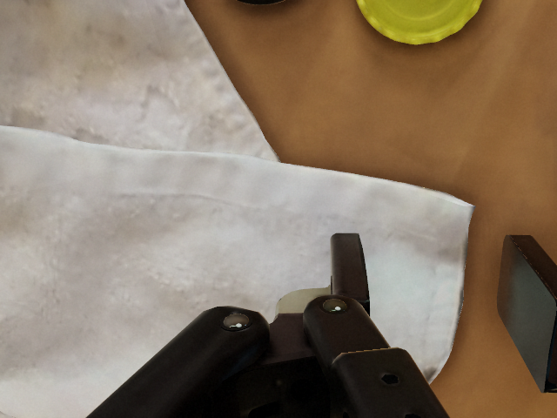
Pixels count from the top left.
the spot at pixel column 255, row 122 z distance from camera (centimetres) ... 17
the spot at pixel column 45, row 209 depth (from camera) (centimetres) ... 18
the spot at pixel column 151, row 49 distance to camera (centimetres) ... 16
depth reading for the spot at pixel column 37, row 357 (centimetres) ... 20
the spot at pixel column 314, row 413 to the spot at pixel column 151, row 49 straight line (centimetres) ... 10
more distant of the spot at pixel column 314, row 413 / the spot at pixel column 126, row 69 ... spot at pixel column 126, row 69
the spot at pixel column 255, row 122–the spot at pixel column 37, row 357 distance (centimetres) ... 10
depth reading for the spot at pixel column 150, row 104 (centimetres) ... 17
